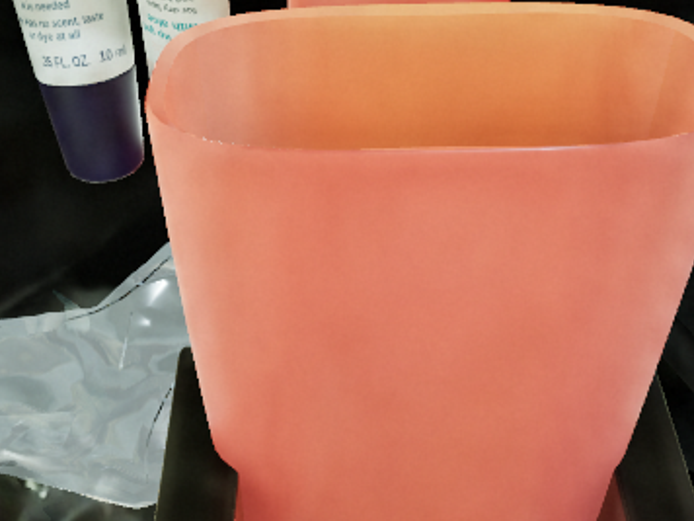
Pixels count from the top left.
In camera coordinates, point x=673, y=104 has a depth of 0.078 m.
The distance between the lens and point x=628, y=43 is 0.078 m.
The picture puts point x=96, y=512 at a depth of 0.260 m.
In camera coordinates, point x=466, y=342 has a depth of 0.076 m.
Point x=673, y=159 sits 0.065 m from the camera.
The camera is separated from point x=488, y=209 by 0.067 m.
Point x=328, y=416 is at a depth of 0.083 m.
